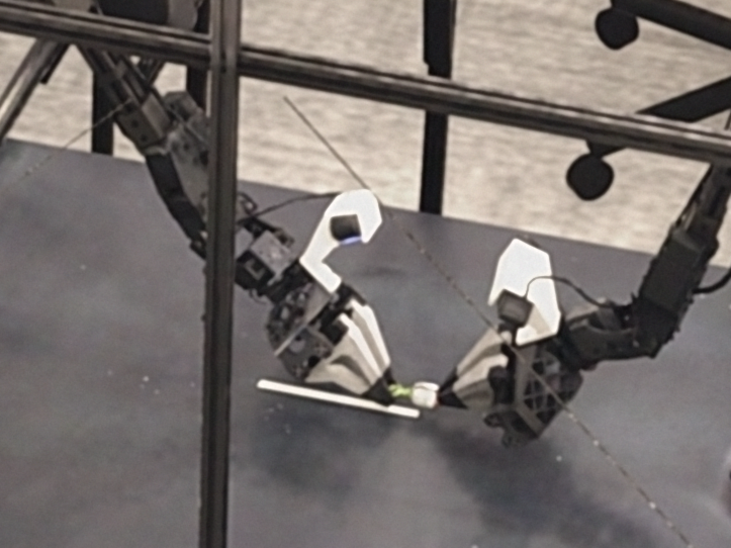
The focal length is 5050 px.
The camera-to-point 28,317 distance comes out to 15.1 ft.
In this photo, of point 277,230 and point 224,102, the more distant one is point 277,230.
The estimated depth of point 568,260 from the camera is 15.5 ft.
